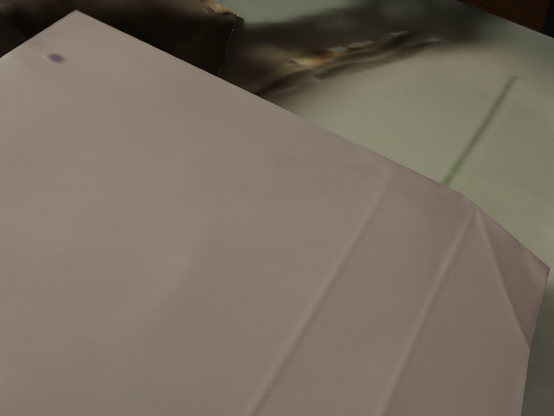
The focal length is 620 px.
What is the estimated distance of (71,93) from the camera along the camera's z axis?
185 millimetres

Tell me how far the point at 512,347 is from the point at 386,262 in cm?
4.6

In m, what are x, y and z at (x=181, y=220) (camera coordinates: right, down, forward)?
(-0.026, 0.003, 0.166)

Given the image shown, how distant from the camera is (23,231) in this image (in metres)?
0.146

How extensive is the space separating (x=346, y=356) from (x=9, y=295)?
83 mm

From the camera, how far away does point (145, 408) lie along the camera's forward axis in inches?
5.28

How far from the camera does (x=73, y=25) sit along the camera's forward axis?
212 millimetres

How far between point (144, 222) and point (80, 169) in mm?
23

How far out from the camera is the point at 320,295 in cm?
16.7

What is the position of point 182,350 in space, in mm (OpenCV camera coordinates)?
(-22, 33, 145)

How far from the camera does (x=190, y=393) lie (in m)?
0.140

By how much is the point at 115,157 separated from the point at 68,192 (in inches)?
0.76

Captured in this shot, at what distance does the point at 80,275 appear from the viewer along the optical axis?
145 mm

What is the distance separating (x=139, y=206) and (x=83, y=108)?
0.040m

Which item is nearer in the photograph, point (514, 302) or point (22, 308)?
point (22, 308)

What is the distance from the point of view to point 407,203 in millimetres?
198

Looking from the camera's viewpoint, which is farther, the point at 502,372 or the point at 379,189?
the point at 379,189

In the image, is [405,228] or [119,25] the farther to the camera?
[119,25]

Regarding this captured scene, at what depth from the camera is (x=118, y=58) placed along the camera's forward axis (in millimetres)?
206

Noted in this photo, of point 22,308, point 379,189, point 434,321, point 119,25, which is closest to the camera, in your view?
point 22,308

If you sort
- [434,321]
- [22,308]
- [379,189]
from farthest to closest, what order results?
[379,189], [434,321], [22,308]

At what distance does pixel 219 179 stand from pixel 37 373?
0.074 metres

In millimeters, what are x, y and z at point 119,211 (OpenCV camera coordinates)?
(-41, 1, 160)
